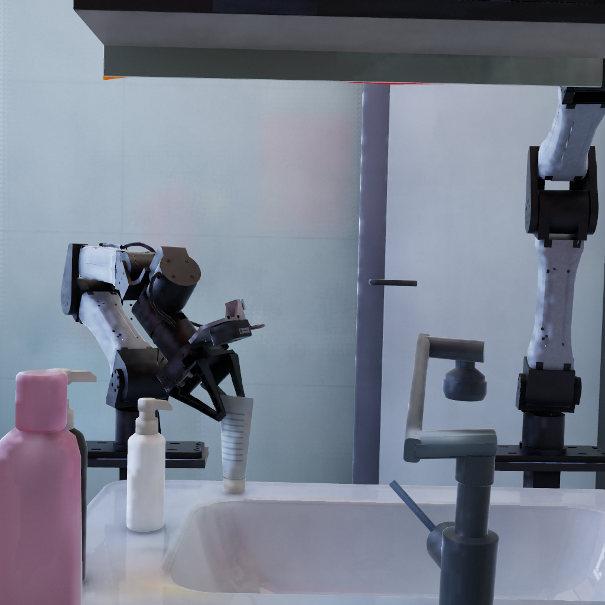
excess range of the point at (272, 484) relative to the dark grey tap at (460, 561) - 42.3 centimeters.
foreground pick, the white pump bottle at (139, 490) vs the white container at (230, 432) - The white pump bottle.
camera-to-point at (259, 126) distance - 204.5 centimeters.
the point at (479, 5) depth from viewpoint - 56.4 centimeters.
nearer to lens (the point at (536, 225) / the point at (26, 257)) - The point at (536, 225).
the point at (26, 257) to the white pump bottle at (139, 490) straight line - 138.0 centimeters.
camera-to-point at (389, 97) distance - 201.5 centimeters.
